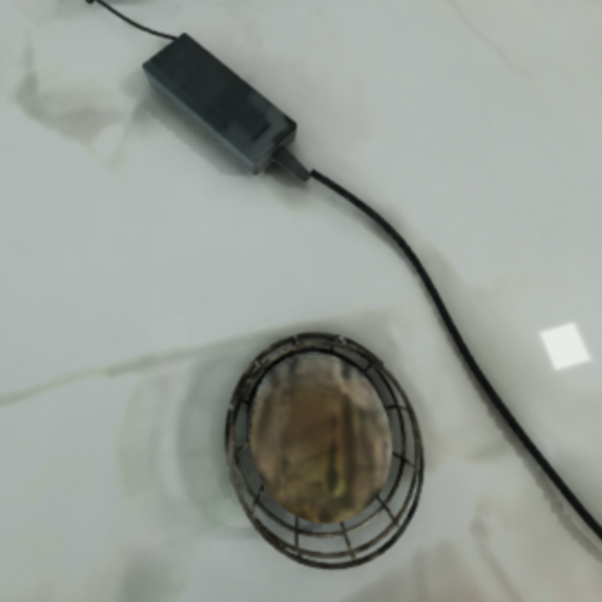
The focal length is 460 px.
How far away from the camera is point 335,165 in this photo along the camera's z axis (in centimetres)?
35.6

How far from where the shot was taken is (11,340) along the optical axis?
1.056 feet

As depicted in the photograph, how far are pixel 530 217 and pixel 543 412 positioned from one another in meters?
0.14

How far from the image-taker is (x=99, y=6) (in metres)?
0.35

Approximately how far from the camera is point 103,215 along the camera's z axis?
0.34m

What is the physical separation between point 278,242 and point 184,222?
7.3cm

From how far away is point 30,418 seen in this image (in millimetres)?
319

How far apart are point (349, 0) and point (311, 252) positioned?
23.8 centimetres

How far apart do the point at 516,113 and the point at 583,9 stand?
0.448 feet

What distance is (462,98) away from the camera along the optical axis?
1.220 feet

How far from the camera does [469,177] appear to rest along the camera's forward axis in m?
0.36

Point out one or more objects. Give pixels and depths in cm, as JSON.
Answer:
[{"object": "black power adapter", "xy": [221, 120], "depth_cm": 31.7}, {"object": "round wire holder", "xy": [231, 434], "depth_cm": 26.7}]

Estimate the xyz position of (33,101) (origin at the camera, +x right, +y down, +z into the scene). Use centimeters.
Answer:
(-22.0, -16.6, 33.8)

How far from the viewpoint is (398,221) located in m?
0.36

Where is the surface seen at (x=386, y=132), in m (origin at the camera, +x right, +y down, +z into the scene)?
(0.069, -0.143, 0.362)
